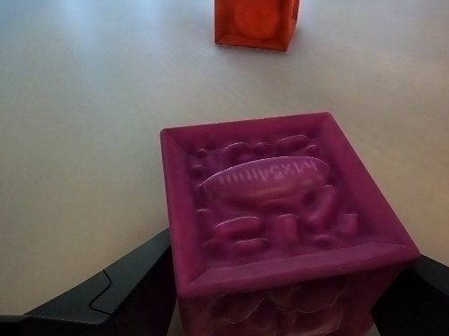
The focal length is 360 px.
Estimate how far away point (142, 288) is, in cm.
7.4
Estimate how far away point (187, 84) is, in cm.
23.3
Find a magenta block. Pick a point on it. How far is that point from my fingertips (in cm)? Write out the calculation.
Where the fingertips would meet: pixel (261, 244), depth ~ 11.3 cm
Magenta block: pixel (247, 215), depth ~ 8.9 cm
Forward = object depth - fingertip depth = 8.9 - 11.3 = -2.4 cm
Right of the fingertips ~ -0.6 cm
Down from the fingertips ~ -1.2 cm
Distance = sqrt(forward**2 + right**2 + down**2) = sqrt((-2.4)**2 + (-0.6)**2 + (-1.2)**2) = 2.7 cm
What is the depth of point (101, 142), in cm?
19.4
